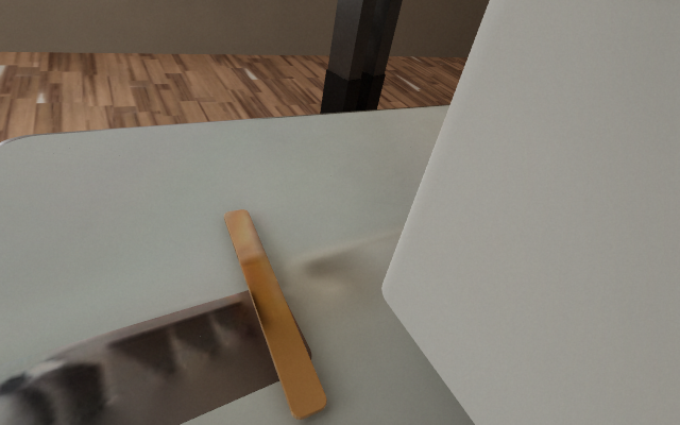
Work out how far the spot at (455, 303) is from the camera's viewpoint. I need it in inches. Return JSON. Answer: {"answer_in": 4.5}
Give me the range from the camera to the wooden stick @ (256, 270). I need it in inches. Return JSON. Answer: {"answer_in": 5.8}
I'd like to know the distance between the wooden stick @ (256, 270) and the spot at (626, 288). I need it in inches. Return JSON. Answer: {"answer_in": 4.7}
